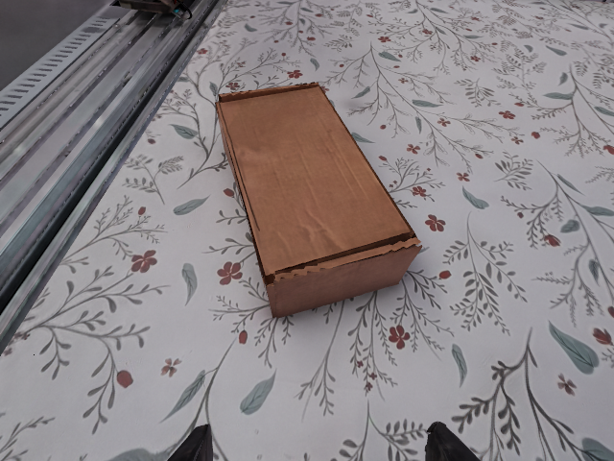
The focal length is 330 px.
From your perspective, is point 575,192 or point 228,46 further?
point 228,46

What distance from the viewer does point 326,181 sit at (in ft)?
0.726

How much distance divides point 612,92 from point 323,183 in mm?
437

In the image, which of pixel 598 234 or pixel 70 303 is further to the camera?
pixel 598 234

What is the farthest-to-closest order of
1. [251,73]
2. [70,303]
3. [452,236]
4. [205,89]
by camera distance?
[251,73]
[205,89]
[452,236]
[70,303]

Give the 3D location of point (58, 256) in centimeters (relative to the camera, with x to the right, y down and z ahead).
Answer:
(-20.1, 2.1, 26.3)

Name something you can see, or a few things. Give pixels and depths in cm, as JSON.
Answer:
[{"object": "brown cardboard box", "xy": [316, 189], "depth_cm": 21.7}]

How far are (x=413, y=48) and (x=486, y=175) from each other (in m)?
0.249

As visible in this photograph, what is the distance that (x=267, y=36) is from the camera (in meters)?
0.455

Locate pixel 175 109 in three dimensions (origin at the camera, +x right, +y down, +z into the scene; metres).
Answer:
(-0.140, -0.129, 0.347)

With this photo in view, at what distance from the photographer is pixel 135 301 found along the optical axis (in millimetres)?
219

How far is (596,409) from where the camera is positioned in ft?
0.630

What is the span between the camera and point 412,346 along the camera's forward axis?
0.209 m

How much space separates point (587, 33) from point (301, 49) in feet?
1.498

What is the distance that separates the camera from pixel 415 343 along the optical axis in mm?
210

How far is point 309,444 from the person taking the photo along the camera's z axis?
6.91 inches

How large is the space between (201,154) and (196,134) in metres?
0.030

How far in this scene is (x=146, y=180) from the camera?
11.20 inches
